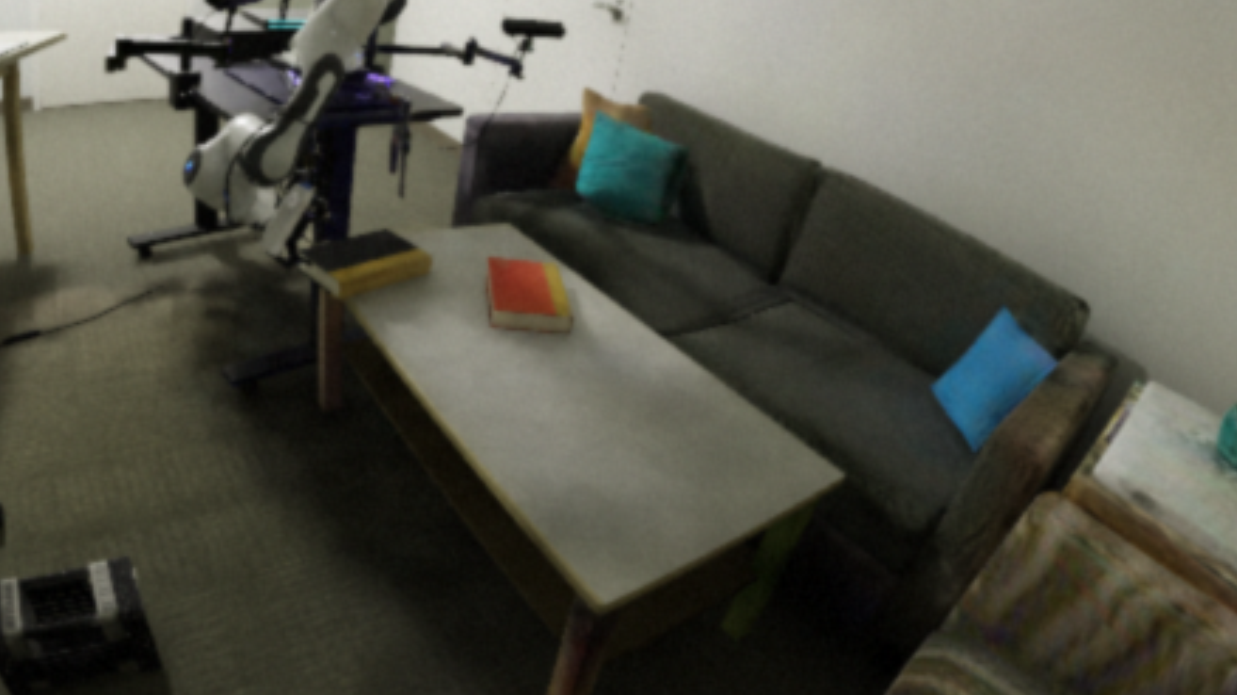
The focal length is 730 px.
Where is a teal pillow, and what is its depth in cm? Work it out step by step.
Location: (611, 179)
Edge pixels: (585, 157), (680, 189)
Span in pixels = √((680 - 585)² + (189 - 157)²) = 100 px
Actual span ≈ 30.3 cm
Depth = focal length · actual span / span in pixels = 730 · 30.3 / 100 = 221.2 cm
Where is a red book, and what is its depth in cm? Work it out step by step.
Location: (529, 295)
Edge pixels: (486, 292), (567, 299)
Span in pixels = √((567 - 486)² + (299 - 292)²) = 81 px
Actual span ≈ 16.7 cm
Depth = focal length · actual span / span in pixels = 730 · 16.7 / 81 = 150.5 cm
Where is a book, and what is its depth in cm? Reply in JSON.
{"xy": [337, 258], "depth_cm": 145.4}
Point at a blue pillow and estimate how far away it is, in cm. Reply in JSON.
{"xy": [978, 371], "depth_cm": 141.2}
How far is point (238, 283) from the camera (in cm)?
224.2
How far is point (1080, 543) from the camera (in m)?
0.80
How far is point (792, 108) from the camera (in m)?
2.17
